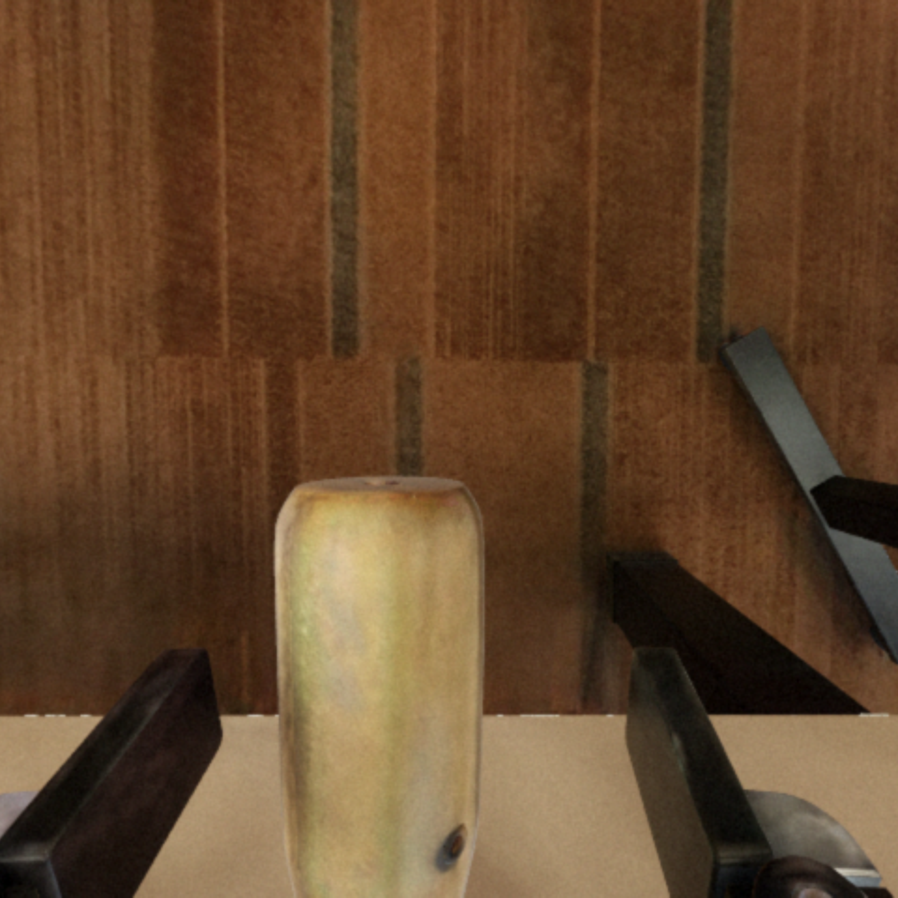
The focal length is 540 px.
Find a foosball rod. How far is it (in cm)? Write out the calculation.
Position in the image: (354, 723)
Endpoints: (276, 687), (482, 687)
Apparent size = 482 - 276 = 206 px
Physical size ≈ 3.4 cm
Depth = focal length × physical size / apparent size = 540 × 3.4 / 206 = 8.9 cm
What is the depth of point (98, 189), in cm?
87.8
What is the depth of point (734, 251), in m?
0.897
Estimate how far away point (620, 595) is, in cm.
84.3
